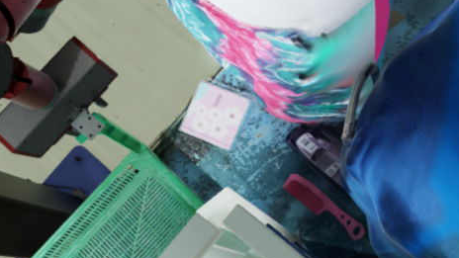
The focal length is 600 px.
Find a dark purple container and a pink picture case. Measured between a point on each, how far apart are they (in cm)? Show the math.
Dark purple container: at (328, 168), depth ≈ 102.1 cm
Pink picture case: at (213, 120), depth ≈ 110.4 cm
Difference in the image plane ≈ 22.3 cm
Depth difference = 110.4 − 102.1 = 8.3 cm
Distance = √(difference in the image plane² + depth difference²) = √(22.3² + 8.3²) = 23.8 cm
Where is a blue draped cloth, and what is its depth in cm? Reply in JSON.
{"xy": [447, 140], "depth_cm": 67.2}
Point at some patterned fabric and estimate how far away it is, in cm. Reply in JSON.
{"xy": [316, 68], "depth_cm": 76.0}
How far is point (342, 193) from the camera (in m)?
1.02
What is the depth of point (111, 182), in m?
1.06
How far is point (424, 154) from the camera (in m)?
0.69
